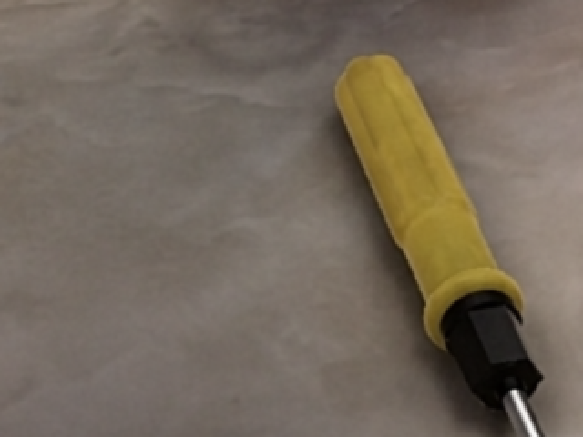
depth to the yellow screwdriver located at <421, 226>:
10.8 inches
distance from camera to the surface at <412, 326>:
10.9 inches
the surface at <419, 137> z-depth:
11.6 inches
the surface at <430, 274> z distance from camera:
10.5 inches
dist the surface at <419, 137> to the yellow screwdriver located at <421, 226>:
1.0 inches
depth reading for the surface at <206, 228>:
11.8 inches
